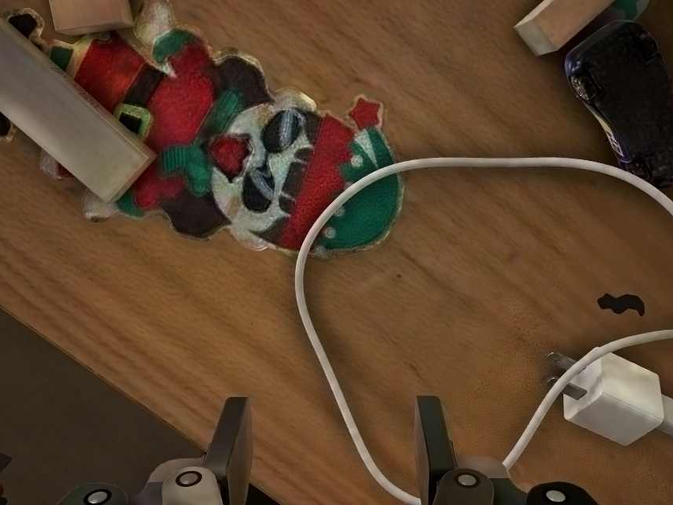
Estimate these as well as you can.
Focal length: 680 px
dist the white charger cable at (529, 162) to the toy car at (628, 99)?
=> around 4.3 centimeters
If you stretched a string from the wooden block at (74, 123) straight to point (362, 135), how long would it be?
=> around 11.0 centimeters
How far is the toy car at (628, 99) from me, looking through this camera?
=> around 24.8 centimeters
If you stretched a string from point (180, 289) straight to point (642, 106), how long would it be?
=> around 19.5 centimeters
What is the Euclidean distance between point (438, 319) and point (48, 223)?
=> around 16.6 centimeters
